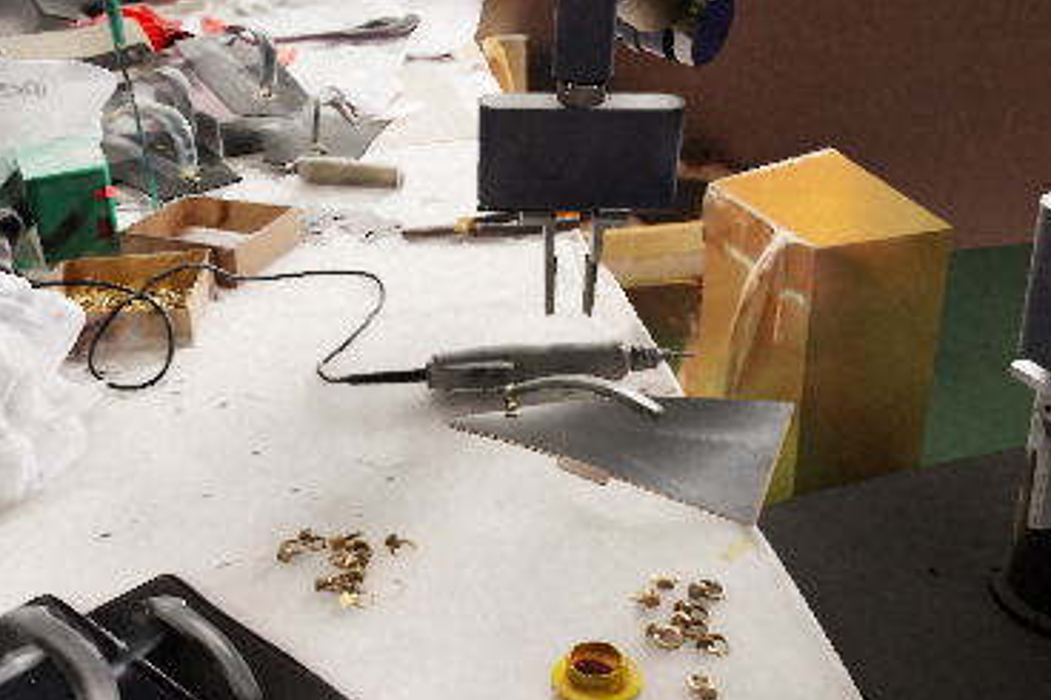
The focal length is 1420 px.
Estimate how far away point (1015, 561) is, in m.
1.436
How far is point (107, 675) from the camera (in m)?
0.817
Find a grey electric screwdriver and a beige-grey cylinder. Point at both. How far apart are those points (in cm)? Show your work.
Grey electric screwdriver: at (466, 361), depth ≈ 117.4 cm
Beige-grey cylinder: at (352, 172), depth ≈ 167.2 cm
Offset in the image plane ≈ 26.2 cm
Depth offset = 167.2 − 117.4 = 49.8 cm
Straight-line distance = √(offset in the image plane² + depth offset²) = √(26.2² + 49.8²) = 56.3 cm
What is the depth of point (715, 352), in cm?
214.0
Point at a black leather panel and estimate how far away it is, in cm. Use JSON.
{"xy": [652, 450], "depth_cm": 102.8}
